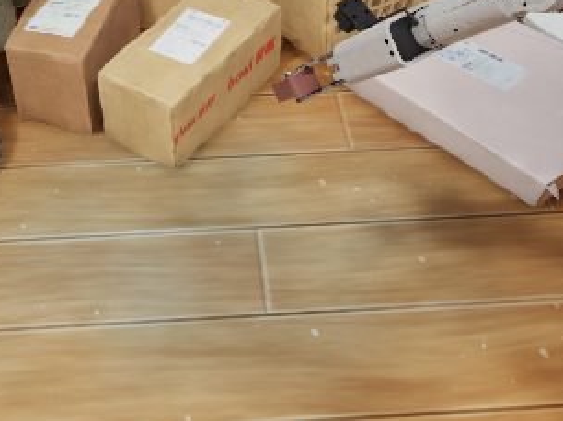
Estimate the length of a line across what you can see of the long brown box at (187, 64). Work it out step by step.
Actual size ≈ 18.4 cm
Edge pixels: (151, 26), (233, 112)
Apparent size = √((233 − 151)² + (112 − 26)²) = 119 px
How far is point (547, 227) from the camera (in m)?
1.126
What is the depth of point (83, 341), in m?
0.994
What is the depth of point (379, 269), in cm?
107.3
